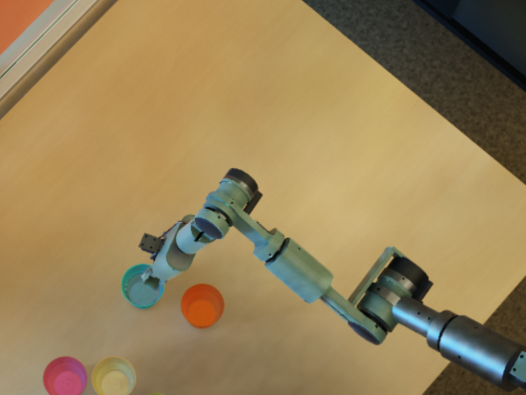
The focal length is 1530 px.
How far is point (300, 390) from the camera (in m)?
2.722
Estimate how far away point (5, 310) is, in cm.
277.1
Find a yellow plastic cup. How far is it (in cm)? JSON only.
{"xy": [110, 374], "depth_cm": 273.3}
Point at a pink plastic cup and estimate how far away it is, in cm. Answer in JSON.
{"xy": [72, 373], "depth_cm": 273.4}
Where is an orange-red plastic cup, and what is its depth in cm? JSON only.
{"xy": [203, 312], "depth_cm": 276.3}
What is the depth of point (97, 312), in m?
2.768
